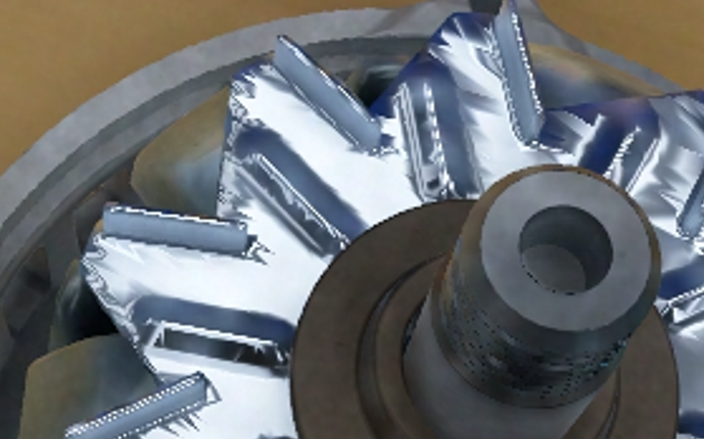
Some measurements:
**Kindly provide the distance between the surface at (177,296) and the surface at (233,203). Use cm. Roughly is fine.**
1 cm

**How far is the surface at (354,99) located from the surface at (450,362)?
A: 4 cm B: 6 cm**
A

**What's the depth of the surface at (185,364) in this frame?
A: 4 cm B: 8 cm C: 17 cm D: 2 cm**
C

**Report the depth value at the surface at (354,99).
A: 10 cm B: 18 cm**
B

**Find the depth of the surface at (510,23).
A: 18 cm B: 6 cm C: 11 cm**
A

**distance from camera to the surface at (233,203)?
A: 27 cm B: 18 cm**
B

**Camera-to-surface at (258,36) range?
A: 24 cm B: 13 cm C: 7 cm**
A

